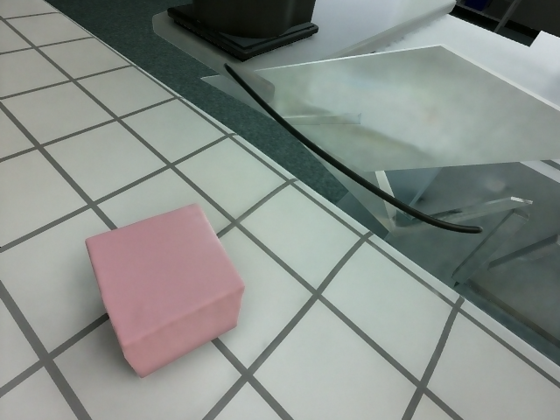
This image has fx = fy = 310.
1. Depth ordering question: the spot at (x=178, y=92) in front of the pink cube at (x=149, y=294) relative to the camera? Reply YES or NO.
NO
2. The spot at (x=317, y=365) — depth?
about 10.8 centimetres
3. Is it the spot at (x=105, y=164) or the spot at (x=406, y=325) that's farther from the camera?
the spot at (x=105, y=164)
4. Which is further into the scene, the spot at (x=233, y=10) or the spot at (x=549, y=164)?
the spot at (x=549, y=164)
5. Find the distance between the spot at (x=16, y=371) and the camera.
about 9.1 centimetres
